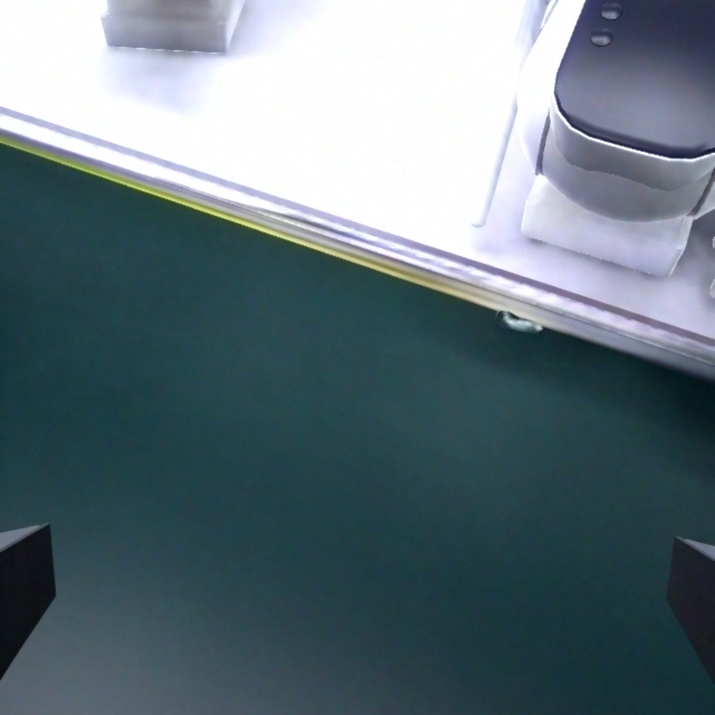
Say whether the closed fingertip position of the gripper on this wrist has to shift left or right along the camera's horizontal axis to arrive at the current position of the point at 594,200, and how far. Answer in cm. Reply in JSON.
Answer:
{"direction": "right", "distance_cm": 8.2}

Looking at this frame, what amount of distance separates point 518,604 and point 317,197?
8.78 inches

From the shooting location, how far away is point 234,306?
410 mm

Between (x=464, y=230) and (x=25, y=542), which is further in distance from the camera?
(x=464, y=230)

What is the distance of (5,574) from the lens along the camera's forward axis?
0.10 meters

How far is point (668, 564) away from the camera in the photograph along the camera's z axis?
0.33m

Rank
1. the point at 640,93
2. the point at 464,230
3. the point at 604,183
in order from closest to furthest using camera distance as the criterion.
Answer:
the point at 640,93 < the point at 604,183 < the point at 464,230

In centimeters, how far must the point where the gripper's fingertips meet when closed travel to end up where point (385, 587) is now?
21.2

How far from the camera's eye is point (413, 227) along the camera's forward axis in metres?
0.41

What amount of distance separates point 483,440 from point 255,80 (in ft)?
0.85

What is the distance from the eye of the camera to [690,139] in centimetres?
24.7

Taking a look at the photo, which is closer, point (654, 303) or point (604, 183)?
point (604, 183)

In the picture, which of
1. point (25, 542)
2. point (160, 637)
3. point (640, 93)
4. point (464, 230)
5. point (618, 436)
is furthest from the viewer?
point (464, 230)

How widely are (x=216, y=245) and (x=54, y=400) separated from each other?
118 millimetres

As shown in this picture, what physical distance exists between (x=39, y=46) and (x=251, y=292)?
0.745 feet

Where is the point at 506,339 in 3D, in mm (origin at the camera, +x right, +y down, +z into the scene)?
(72, -9, 400)

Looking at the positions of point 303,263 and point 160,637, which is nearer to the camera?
point 160,637

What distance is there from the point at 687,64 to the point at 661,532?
186mm

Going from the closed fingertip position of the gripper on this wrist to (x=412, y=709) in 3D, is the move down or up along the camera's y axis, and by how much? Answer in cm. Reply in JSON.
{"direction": "down", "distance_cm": 9.1}

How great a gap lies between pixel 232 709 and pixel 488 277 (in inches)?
8.96

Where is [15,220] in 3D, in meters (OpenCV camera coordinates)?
(-0.184, -0.074, 0.444)

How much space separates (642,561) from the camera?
0.33 m

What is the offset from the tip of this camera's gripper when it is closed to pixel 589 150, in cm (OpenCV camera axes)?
(7.3, -10.1, 14.2)

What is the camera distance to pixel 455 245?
1.329 feet

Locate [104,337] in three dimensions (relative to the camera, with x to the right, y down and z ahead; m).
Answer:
(-0.122, -0.009, 0.396)

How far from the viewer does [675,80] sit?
25.1 centimetres

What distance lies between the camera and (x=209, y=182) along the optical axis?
0.45 m
